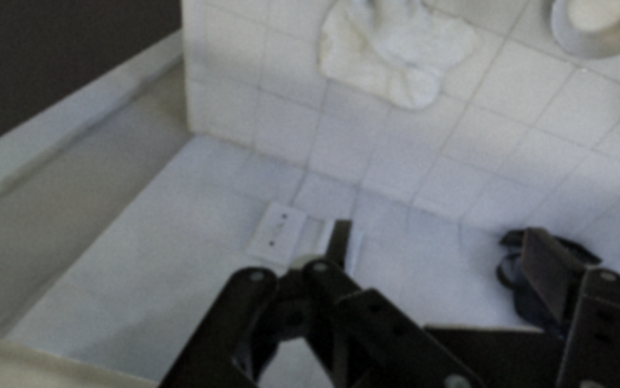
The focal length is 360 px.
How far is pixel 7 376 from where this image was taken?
18.7 cm

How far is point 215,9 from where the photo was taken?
553 millimetres

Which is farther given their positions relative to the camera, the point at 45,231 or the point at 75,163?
the point at 75,163

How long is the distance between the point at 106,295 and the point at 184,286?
8.7cm

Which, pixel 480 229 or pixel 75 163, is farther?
pixel 480 229

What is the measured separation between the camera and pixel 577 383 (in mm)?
62

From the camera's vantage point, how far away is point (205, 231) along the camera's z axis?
1.959 ft

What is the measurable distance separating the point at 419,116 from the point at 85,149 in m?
0.560

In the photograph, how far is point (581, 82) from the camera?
446 millimetres

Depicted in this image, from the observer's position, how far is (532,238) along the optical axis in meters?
0.135

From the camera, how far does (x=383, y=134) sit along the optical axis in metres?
0.613

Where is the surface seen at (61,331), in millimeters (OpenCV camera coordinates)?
(-272, 153, 482)

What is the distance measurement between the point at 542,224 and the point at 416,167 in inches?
11.25

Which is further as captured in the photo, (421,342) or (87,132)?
(87,132)

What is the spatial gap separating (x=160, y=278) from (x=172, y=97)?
422 millimetres

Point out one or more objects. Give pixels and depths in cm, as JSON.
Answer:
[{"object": "crumpled white sheet", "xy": [388, 49], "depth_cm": 48.3}]

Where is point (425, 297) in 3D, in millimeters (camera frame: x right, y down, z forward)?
(200, 168, 580)

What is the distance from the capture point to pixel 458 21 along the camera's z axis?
448mm
